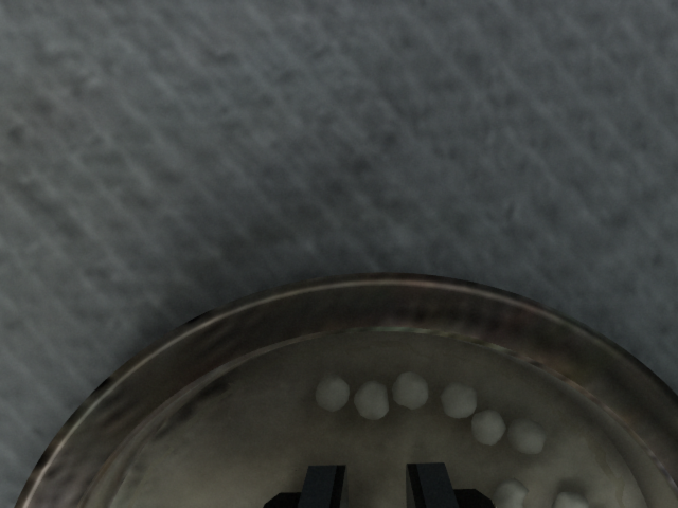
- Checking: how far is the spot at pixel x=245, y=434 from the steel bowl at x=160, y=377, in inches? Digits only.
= 1.0
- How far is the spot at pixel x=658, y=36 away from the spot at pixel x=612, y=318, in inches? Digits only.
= 2.3
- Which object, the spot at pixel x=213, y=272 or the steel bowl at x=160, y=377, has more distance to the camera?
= spot at pixel x=213, y=272
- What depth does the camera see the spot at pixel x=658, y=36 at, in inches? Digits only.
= 6.6
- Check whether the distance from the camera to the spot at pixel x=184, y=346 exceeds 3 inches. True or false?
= True
